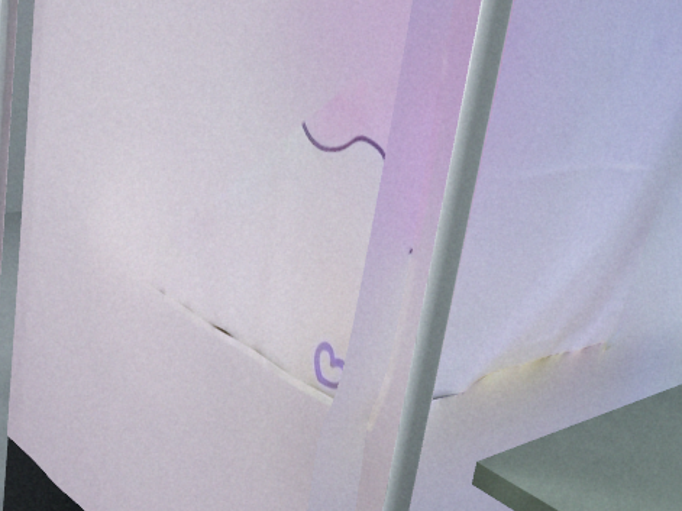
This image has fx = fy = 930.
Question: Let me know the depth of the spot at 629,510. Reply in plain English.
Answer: 831 mm.

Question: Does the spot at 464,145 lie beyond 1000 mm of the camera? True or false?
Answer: false

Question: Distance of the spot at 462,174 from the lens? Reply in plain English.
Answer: The spot at 462,174 sits about 746 mm away.

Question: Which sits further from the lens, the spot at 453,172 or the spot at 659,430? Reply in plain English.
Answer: I think the spot at 659,430.

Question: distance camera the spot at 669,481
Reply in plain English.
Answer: Close to 897 mm.

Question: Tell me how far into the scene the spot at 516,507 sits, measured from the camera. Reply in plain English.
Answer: Around 846 mm.

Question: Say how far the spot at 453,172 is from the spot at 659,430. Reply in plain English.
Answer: roughly 447 mm

